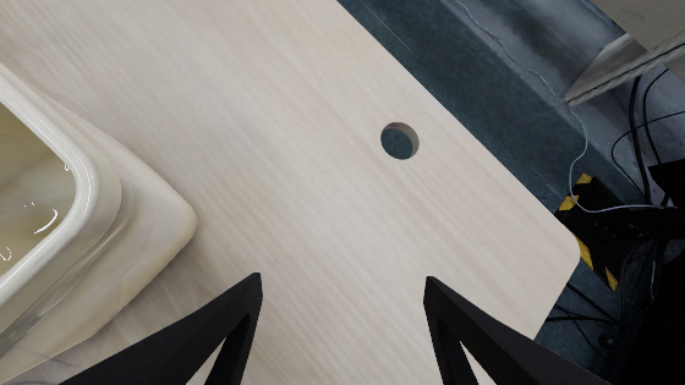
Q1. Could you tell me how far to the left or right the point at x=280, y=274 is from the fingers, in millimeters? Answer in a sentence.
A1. Relative to the jaws, the side-to-side position of the point at x=280, y=274 is 60 mm left.

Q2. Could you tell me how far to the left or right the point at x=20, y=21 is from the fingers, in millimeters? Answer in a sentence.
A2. Relative to the jaws, the side-to-side position of the point at x=20, y=21 is 355 mm left.

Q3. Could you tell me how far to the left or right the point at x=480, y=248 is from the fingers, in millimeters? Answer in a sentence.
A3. Relative to the jaws, the side-to-side position of the point at x=480, y=248 is 156 mm right.

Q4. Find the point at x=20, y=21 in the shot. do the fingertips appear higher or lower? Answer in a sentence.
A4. In the shot, the fingertips appear lower than the point at x=20, y=21.

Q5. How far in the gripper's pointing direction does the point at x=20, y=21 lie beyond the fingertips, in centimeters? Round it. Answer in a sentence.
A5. Moving straight along its axis, the tool tip reaches the level of the point at x=20, y=21 after 22 cm.

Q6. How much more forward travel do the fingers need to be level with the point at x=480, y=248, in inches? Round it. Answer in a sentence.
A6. Looking down the gripper's axis, the fingertips are behind the point at x=480, y=248 by 7 in.

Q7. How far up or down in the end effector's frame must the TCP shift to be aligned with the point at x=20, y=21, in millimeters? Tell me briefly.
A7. Move the gripper 148 mm up.

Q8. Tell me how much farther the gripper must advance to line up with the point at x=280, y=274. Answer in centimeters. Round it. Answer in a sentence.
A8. Looking down the gripper's axis, the fingertips are behind the point at x=280, y=274 by 12 cm.

